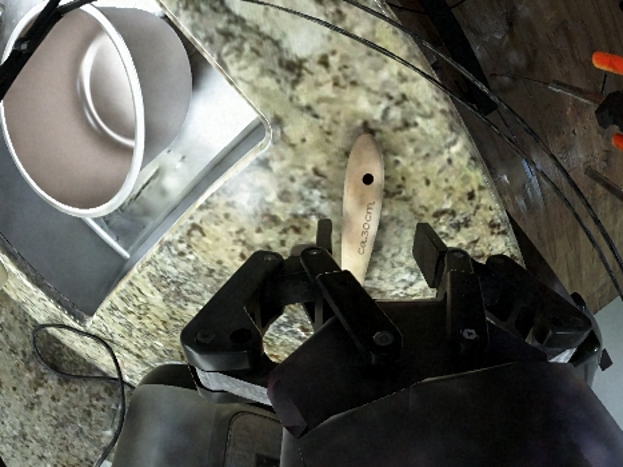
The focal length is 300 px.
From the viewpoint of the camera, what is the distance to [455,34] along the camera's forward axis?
2.266ft

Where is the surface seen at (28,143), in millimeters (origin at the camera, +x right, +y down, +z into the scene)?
(-303, -84, 210)

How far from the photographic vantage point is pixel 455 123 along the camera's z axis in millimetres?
154

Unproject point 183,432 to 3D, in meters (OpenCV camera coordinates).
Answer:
(-0.136, 0.209, 0.249)

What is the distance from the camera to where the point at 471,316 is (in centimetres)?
8.0

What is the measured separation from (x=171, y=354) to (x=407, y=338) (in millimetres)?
339

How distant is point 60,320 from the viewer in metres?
0.325

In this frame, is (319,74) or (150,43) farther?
(150,43)

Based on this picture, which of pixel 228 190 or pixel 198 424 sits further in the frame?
pixel 198 424

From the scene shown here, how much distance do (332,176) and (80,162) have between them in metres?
0.301

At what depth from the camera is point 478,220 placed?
195mm

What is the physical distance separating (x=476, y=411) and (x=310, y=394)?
42mm

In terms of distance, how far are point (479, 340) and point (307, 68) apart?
0.145 m

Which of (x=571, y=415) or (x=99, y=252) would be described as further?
(x=99, y=252)

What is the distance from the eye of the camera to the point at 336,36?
130 millimetres

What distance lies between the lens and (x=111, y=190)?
0.828ft

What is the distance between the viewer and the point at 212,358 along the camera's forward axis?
7.5 cm
